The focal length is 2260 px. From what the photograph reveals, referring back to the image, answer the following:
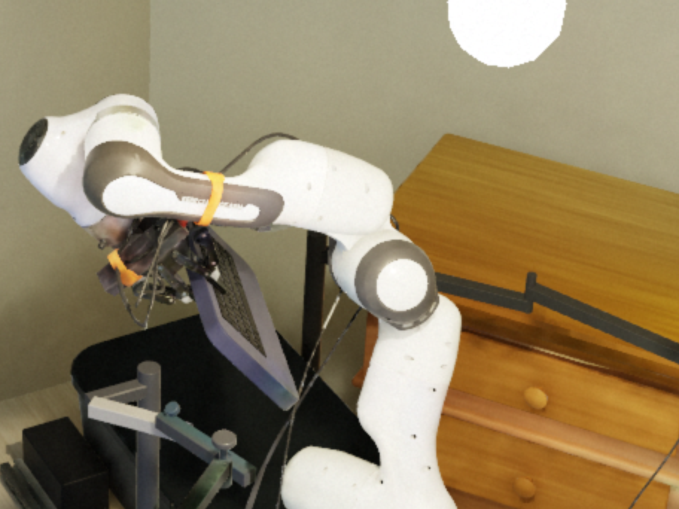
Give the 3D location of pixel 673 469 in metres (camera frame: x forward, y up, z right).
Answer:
(3.964, -0.376, 0.584)

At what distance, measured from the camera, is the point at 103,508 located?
3.574 metres

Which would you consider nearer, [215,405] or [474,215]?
[215,405]

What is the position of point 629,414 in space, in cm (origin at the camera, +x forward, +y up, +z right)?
(393.6, -27.8, 50.2)

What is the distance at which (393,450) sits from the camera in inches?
117.65

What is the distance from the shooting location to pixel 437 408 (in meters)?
3.010

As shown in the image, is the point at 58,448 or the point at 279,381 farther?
the point at 58,448

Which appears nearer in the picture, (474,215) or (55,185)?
(55,185)

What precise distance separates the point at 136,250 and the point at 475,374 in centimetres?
128.1

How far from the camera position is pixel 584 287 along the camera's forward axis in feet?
13.052

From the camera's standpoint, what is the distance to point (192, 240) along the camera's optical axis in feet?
10.194

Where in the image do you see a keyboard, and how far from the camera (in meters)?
(253,347), 2.979 meters

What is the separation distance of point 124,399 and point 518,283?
1155mm

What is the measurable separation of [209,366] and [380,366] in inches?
26.92

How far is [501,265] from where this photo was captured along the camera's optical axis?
13.203 ft

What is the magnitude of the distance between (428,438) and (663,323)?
3.277 ft

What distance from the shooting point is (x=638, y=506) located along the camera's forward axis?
4.027 metres

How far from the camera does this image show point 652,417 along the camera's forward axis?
154.24 inches
